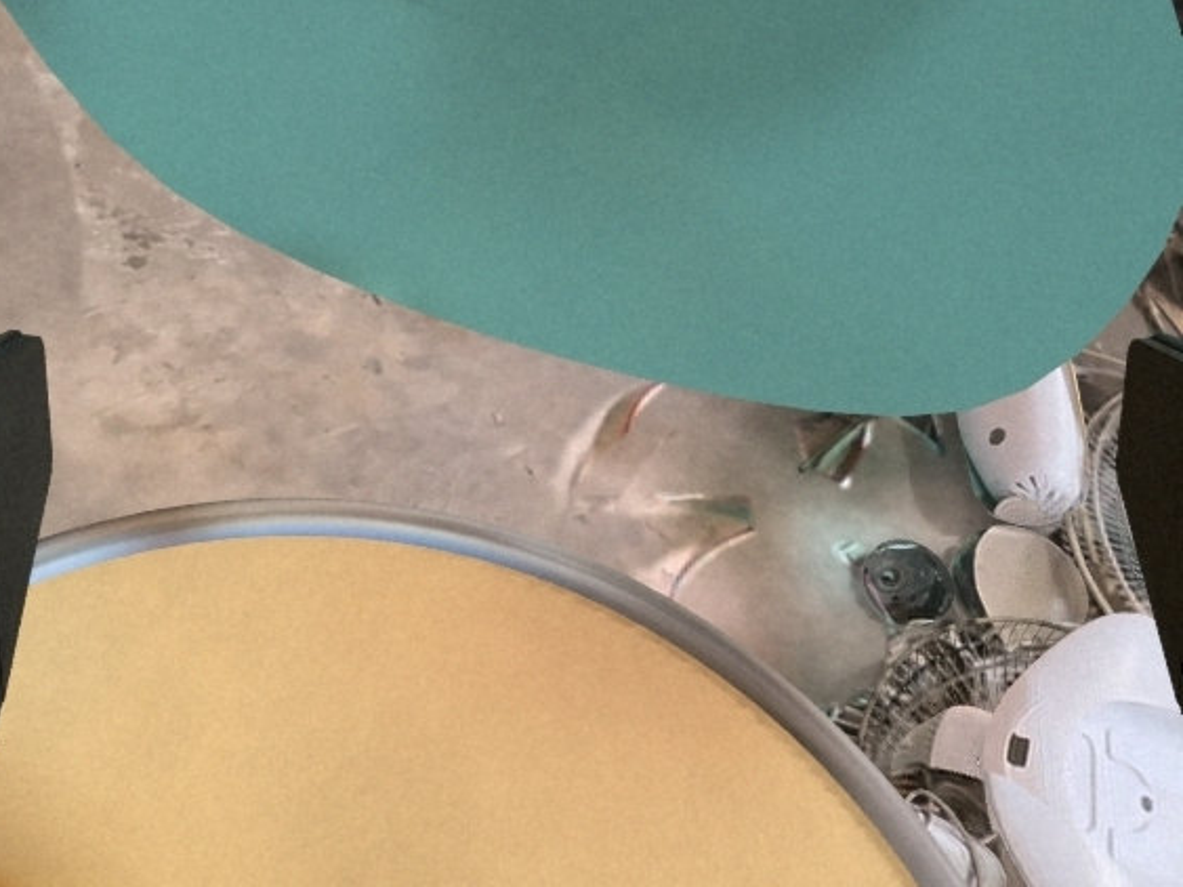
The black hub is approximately 74 mm in width.
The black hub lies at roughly 1112 mm from the camera.
